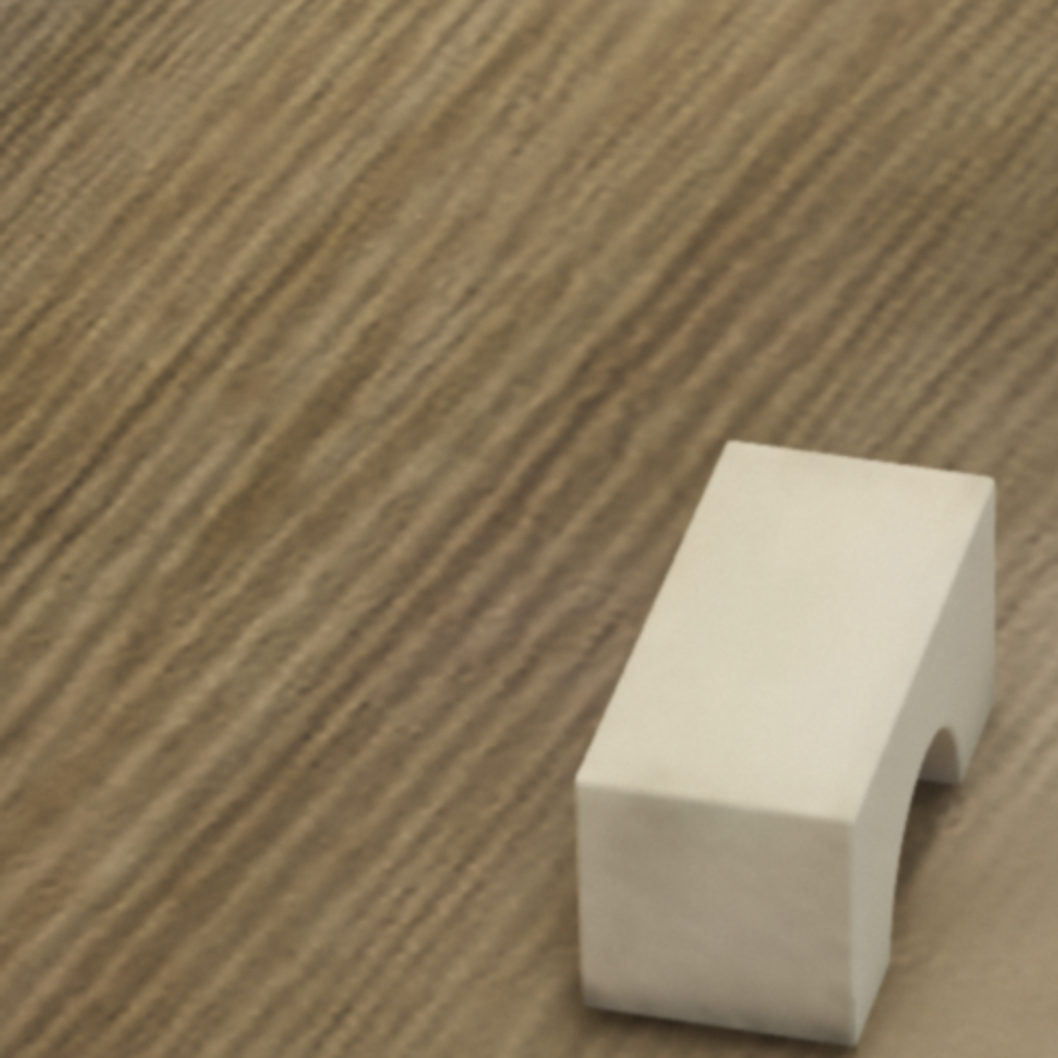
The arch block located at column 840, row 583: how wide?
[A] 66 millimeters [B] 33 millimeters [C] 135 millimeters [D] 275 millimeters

[B]

